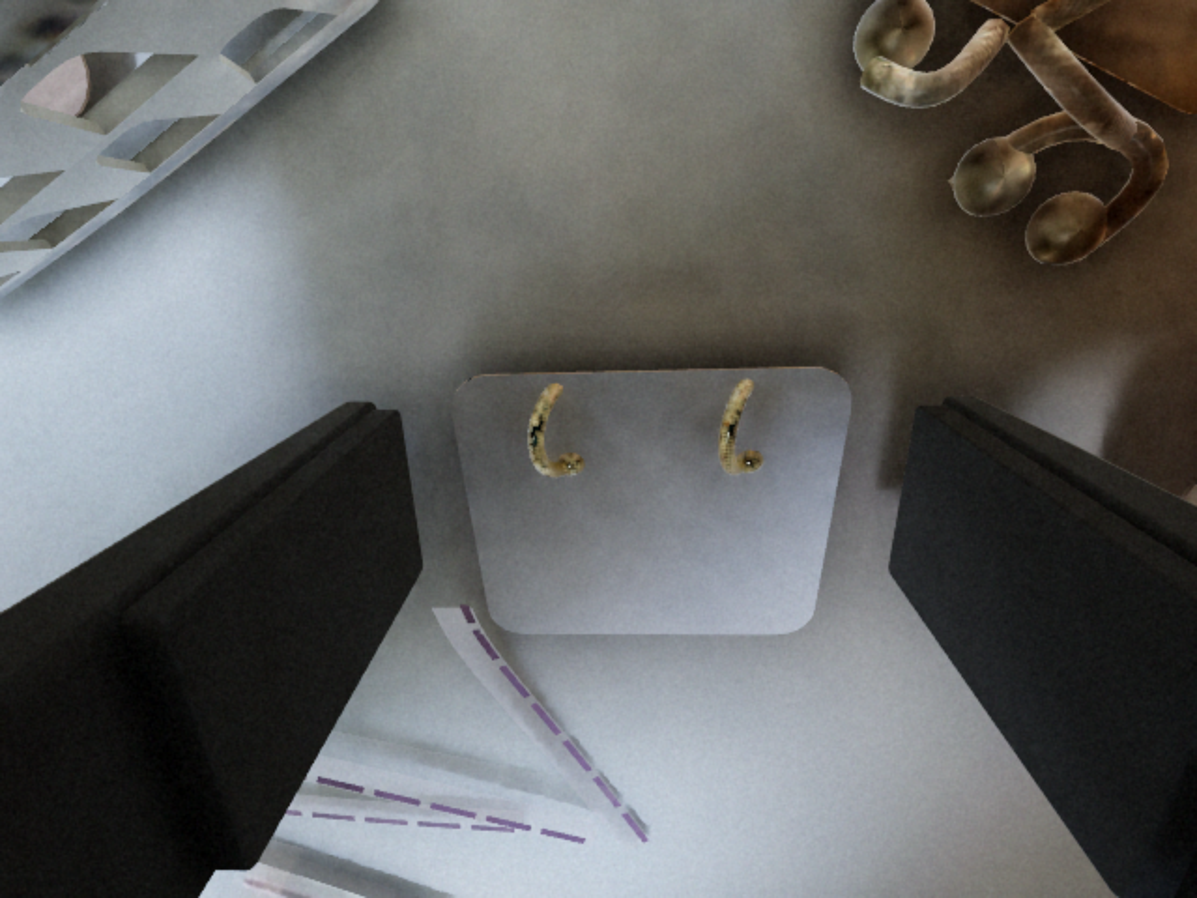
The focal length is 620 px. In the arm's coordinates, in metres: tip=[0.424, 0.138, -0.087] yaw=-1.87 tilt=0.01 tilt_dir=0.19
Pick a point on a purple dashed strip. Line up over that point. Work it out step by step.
Purple dashed strip: at (533, 719)
Spot straight below the gripper: (649, 471)
Offset right in the picture ~ -0.019 m
Offset up in the picture ~ -0.049 m
Picture right, in the arm's axes = (cos(yaw), sin(yaw)) = (cos(-1.87), sin(-1.87)) = (-0.295, -0.956)
Picture up, in the arm's axes = (-sin(yaw), cos(yaw)) = (0.956, -0.295)
Move = offset right * picture right + offset up * picture up = -0.019 * (-0.295, -0.956) + (-0.049) * (0.956, -0.295) = (-0.041, 0.033) m
New position = tip + move = (0.424, 0.138) + (-0.041, 0.033) = (0.383, 0.171) m
Length of the move = sqrt((-0.041)**2 + 0.033**2) = 0.053 m
Lined up before moving (within 0.02 m)? 0.053 >= 0.02, so no
